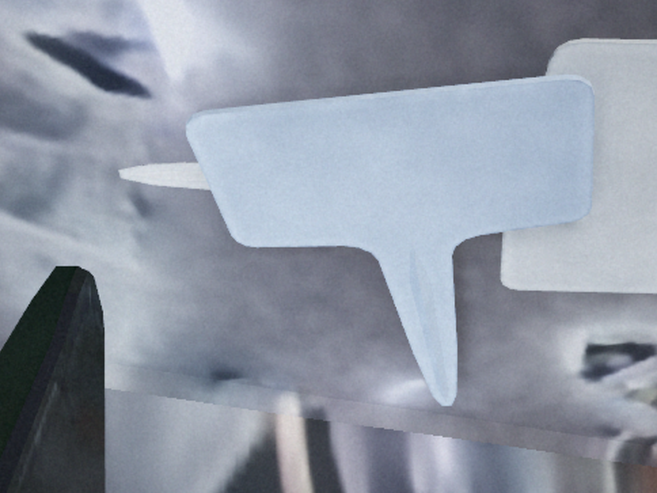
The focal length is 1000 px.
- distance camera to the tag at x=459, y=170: 6 inches
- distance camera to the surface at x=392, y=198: 6 inches
